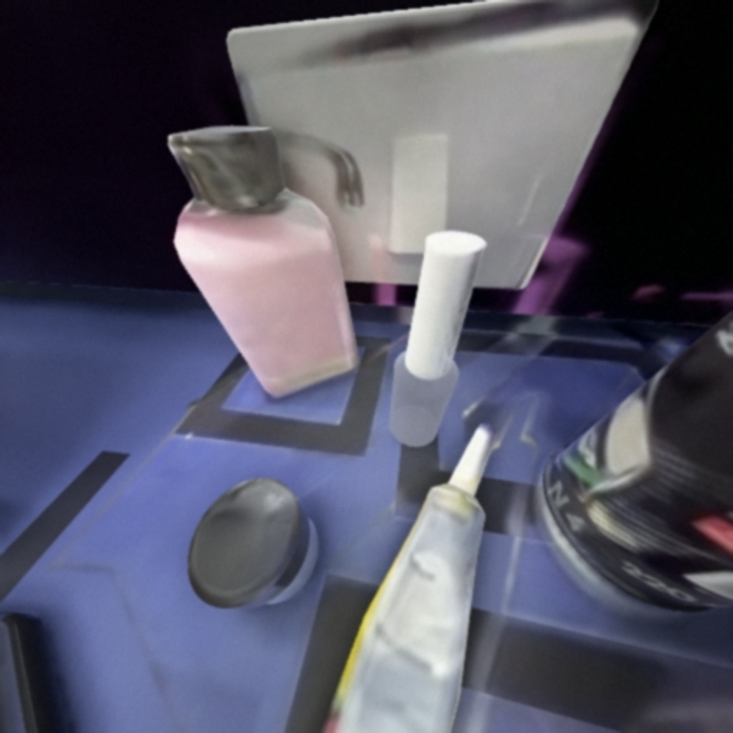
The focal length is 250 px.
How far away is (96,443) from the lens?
0.128 metres

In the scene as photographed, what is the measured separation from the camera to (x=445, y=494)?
0.282ft

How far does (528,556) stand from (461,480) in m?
0.036

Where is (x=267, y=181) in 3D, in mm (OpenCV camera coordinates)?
(-35, -64, 86)

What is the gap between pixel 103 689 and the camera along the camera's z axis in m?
0.072

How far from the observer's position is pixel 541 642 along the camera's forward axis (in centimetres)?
7.5

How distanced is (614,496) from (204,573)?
0.114 m

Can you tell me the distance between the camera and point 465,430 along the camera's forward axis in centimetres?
12.5

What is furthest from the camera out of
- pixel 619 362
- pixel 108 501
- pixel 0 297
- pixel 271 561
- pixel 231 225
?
pixel 0 297

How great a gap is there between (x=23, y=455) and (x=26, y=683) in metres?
0.106

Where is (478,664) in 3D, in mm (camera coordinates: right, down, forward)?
(33, 87, 73)

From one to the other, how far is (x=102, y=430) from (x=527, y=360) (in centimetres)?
24.7

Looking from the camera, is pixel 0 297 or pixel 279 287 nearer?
pixel 279 287

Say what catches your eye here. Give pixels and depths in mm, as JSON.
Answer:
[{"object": "translucent brush bottle", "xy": [427, 397], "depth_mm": 90}, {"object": "pink pump bottle", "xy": [267, 251], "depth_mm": 94}, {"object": "dark grey round lid", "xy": [254, 551], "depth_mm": 64}, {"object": "small glue tube", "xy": [408, 634], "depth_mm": 68}]

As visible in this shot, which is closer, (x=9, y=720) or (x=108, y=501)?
(x=9, y=720)

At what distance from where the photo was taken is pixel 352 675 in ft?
0.220

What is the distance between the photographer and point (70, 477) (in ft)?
0.381

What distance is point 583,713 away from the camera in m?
0.066
